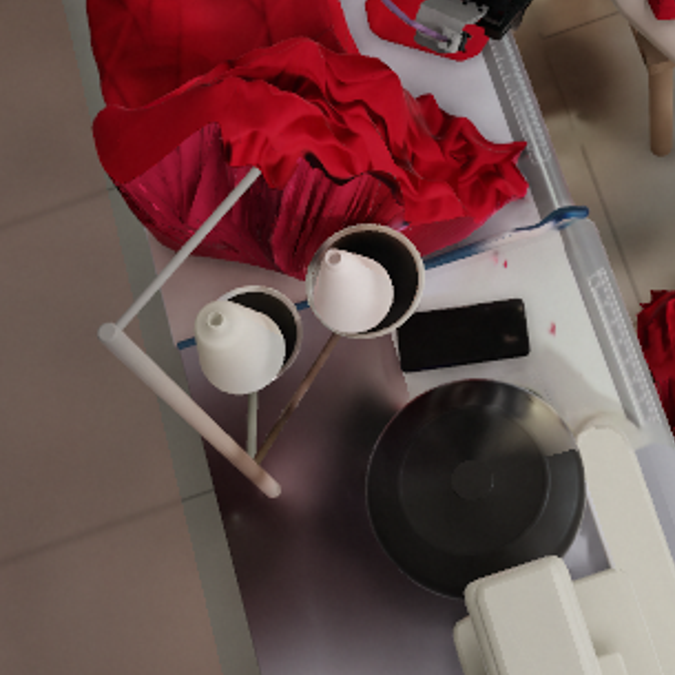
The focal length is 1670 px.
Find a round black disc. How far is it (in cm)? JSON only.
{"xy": [492, 474], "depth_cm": 181.6}
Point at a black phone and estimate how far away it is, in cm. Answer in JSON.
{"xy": [499, 322], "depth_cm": 193.7}
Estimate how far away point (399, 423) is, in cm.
185.7
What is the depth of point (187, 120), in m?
1.80
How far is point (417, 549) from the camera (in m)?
1.80
